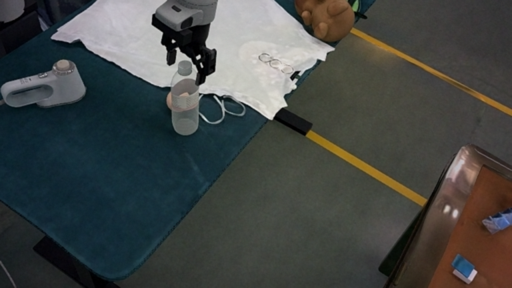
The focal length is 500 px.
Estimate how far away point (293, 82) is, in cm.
147.1
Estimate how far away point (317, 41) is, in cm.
160.2
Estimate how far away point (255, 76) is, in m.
1.47
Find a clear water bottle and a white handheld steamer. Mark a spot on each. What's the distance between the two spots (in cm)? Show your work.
Clear water bottle: at (181, 83), depth ≈ 117.7 cm
White handheld steamer: at (56, 85), depth ≈ 129.0 cm
Gap across the image ≈ 33.6 cm
Depth gap = 129.0 - 117.7 = 11.3 cm
Distance = √(gap across the image² + depth gap²) = √(33.6² + 11.3²) = 35.4 cm
